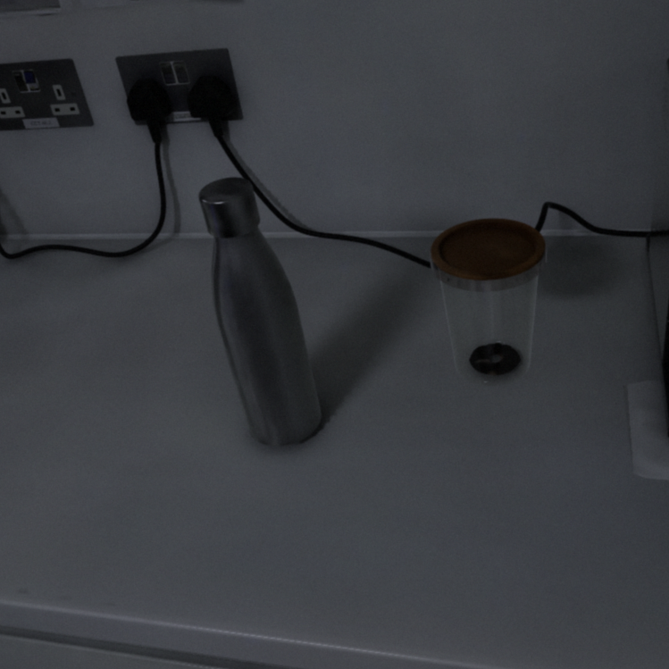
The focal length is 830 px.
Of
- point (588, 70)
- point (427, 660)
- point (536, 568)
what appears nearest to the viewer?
point (427, 660)

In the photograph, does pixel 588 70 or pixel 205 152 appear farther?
pixel 205 152

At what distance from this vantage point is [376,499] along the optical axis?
701 millimetres

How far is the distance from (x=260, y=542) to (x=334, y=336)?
28.0 centimetres

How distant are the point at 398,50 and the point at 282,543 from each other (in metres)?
0.55

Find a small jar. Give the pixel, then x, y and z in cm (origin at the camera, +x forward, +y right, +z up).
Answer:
[505,336], at (75.1, 15.4, -0.2)

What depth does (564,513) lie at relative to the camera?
0.66m

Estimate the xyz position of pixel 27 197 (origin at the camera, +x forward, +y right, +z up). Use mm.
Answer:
(1159, -428, 190)

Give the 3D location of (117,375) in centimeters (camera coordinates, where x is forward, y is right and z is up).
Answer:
(89.8, -23.4, -4.4)

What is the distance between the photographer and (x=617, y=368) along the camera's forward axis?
0.79 meters

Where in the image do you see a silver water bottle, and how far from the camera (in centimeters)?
(263, 302), 67.6 centimeters

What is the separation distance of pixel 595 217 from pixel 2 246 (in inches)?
31.97

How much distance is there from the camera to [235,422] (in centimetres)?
80.7

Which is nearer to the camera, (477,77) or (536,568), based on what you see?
(536,568)

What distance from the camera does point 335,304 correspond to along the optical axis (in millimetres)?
947

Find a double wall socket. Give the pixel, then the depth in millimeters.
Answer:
(29,96), 1055 millimeters

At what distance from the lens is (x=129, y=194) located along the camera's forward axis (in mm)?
1113

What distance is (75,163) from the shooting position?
43.43 inches

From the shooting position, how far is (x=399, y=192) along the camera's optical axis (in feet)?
3.33

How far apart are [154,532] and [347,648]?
20.6 cm
